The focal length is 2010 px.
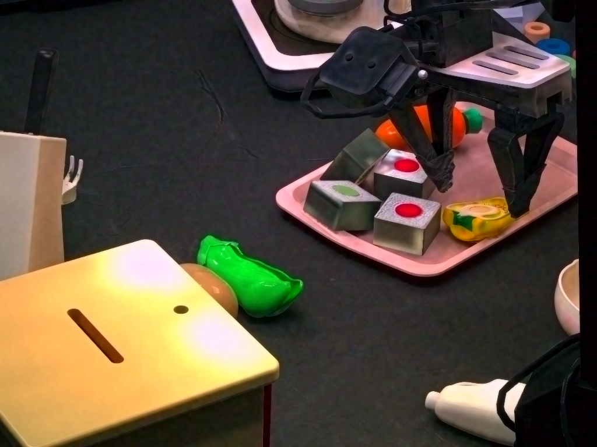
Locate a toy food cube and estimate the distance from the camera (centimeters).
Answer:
[349,201], 136.8 centimeters

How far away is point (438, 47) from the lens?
1.287 metres

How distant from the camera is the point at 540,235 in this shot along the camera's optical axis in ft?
4.601

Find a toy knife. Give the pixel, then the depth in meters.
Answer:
(42, 77), 1.238 meters

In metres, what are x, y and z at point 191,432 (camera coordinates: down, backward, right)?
(0.111, -1.070, -0.057)

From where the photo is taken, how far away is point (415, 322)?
1308 mm

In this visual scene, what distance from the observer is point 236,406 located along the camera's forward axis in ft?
3.542

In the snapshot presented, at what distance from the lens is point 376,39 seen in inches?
49.96

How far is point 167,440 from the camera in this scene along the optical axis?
1.063m

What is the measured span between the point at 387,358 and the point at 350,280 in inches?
3.63

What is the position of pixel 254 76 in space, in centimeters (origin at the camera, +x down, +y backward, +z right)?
(-11.7, -159.4, -3.5)

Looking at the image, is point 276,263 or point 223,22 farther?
point 223,22

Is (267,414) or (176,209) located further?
(176,209)

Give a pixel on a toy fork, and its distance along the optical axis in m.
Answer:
(69, 187), 1.312 m

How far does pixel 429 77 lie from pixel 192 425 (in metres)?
0.369

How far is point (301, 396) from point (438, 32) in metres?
0.249

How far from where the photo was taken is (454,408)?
1.196m

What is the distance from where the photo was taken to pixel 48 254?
4.169ft

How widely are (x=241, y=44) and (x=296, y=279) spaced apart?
0.350 m

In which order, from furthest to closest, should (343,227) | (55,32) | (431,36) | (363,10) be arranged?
(55,32)
(363,10)
(343,227)
(431,36)
